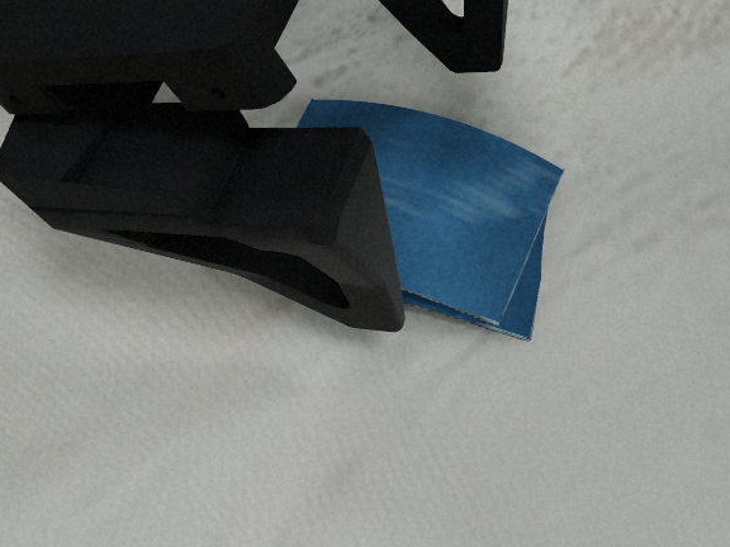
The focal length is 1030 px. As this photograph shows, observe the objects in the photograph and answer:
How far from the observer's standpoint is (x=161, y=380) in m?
0.256

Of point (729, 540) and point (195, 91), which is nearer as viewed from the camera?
point (195, 91)

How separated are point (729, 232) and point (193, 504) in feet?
0.496

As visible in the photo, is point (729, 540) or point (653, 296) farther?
point (653, 296)

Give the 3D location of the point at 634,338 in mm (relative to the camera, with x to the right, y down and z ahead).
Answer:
(67, 16, 254)

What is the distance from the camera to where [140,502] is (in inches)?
9.57

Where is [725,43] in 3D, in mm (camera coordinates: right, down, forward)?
(103, -66, 292)

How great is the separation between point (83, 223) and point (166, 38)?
4.9cm

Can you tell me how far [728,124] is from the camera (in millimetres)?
280

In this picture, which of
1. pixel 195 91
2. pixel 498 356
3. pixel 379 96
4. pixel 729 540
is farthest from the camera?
pixel 379 96

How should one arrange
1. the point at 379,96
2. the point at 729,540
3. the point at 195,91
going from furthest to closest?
the point at 379,96 → the point at 729,540 → the point at 195,91

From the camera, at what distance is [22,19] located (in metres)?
0.173

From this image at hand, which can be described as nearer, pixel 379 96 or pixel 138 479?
pixel 138 479

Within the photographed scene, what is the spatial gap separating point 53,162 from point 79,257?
9.8cm

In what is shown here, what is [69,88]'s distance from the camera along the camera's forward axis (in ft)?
0.575

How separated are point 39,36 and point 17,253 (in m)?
0.119

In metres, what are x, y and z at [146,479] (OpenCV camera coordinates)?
(-0.052, 0.049, 0.245)

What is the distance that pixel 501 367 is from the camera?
9.95 inches

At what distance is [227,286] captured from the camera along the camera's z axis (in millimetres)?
267

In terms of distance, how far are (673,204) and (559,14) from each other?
6.9 cm

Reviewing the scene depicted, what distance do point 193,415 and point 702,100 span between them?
162 millimetres

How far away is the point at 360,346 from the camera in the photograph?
25.7 cm

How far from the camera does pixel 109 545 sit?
23.9 centimetres
